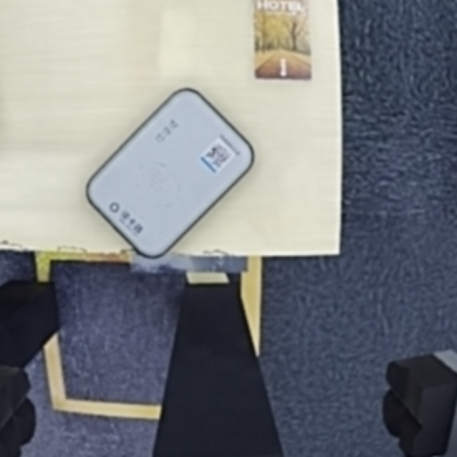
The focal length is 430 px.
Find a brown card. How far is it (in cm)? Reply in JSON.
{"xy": [286, 29], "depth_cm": 37.8}
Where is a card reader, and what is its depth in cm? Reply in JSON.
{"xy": [154, 184], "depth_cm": 35.8}
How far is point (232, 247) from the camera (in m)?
0.383
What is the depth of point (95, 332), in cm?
111.1
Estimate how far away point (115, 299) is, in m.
1.111
